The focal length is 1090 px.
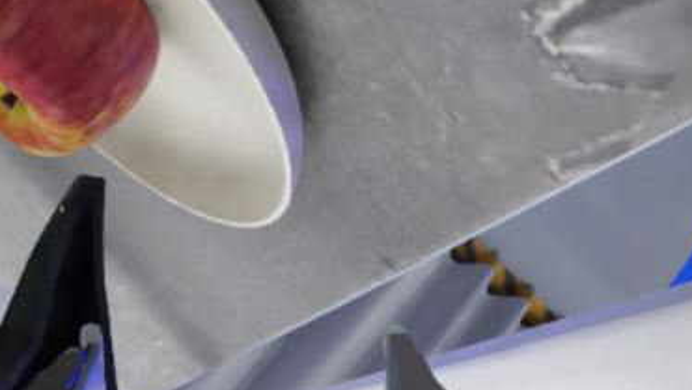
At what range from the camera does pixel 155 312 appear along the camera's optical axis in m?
0.77

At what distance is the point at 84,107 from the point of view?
0.37 metres

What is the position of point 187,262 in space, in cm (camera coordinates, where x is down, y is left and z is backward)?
(3.9, 9.1, -62.8)

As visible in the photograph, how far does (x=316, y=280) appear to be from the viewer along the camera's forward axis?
1.674ft

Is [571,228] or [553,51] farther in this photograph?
[571,228]

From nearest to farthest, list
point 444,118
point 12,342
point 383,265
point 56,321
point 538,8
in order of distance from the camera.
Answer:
1. point 538,8
2. point 444,118
3. point 12,342
4. point 56,321
5. point 383,265

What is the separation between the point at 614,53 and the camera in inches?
10.29

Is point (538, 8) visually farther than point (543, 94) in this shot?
No

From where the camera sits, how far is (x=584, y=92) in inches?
11.01

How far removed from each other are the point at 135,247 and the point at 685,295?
41.6cm

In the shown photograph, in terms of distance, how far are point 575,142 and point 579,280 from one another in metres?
1.69

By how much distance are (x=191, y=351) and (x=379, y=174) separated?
435 millimetres

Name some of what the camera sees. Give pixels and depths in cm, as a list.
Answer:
- red apple (45, 60): 36.0 cm

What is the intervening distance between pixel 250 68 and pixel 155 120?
0.512 ft

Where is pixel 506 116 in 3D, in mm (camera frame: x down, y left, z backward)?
(-22, -45, -310)

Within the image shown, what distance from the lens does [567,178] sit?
1.026 ft

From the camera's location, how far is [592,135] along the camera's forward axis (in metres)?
0.29

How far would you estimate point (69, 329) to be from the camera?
1.283 feet
